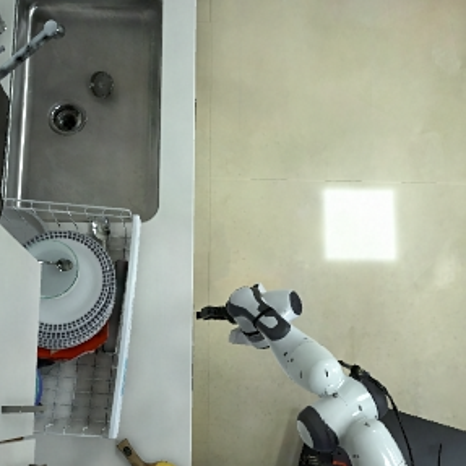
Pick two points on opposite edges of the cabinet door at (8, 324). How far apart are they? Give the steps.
True size ≈ 34.3 cm
Edge pixels: (2, 441), (13, 237)
Apparent size = √((13 − 2)² + (441 − 237)²) = 204 px
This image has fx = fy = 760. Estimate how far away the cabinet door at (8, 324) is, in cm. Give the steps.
Distance = focal length × true size ÷ apparent size = 760 × 34.3 ÷ 204 = 127.8 cm
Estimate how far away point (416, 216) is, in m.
3.09
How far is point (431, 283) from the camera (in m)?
3.04
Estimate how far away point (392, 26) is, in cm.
326.7
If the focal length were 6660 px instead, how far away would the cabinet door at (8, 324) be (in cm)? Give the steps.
Distance = focal length × true size ÷ apparent size = 6660 × 34.3 ÷ 204 = 1119.8 cm
